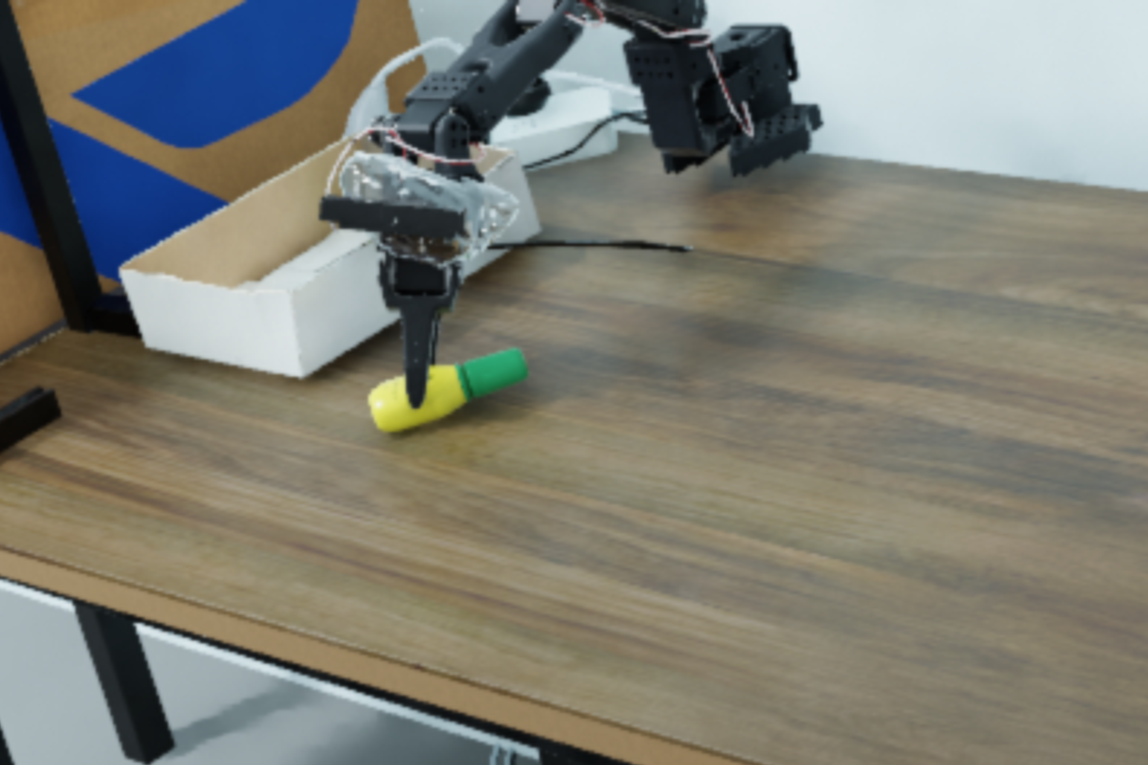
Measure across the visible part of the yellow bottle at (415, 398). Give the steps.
Real size ≈ 6.3 cm
Edge pixels: (371, 413), (469, 381)
Size in pixels = sqrt((469 - 371)^2 + (413 - 381)^2) = 103 px
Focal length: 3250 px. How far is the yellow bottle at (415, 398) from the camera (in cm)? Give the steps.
Distance = focal length * real size / size in pixels = 3250 * 6.3 / 103 = 198.8 cm
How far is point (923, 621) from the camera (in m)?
1.628
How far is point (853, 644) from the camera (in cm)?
162.4
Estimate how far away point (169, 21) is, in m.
2.332
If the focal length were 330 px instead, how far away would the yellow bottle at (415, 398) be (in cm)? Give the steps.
Distance = focal length * real size / size in pixels = 330 * 6.3 / 103 = 20.2 cm
